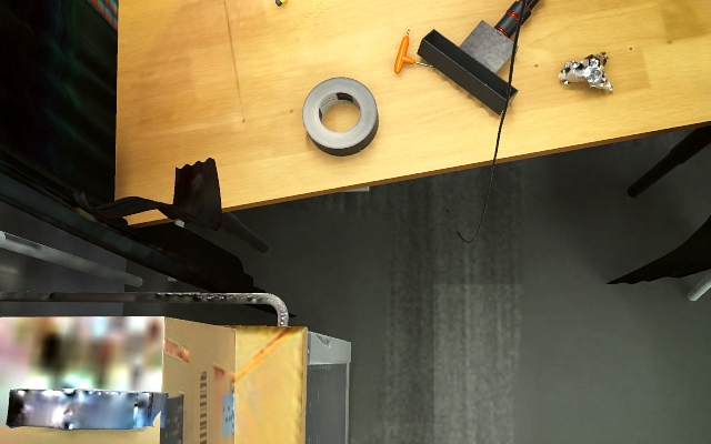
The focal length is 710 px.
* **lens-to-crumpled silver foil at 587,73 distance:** 115 centimeters
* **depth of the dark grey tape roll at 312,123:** 118 centimeters
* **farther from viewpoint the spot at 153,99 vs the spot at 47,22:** the spot at 47,22
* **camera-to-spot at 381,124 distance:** 122 centimeters
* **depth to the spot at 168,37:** 129 centimeters
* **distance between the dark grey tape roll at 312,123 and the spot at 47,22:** 68 centimeters
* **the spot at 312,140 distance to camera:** 119 centimeters
